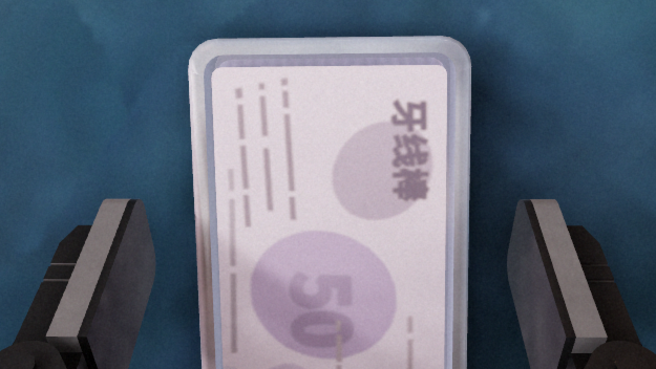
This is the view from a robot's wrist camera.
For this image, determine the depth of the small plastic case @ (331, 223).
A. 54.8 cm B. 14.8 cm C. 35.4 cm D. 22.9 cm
B.
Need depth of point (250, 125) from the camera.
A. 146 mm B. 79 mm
A.
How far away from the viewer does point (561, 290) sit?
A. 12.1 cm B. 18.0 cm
A.
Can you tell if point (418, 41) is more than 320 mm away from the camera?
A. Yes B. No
B.
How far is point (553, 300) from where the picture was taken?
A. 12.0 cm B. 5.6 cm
A.
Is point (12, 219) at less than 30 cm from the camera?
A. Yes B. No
A.
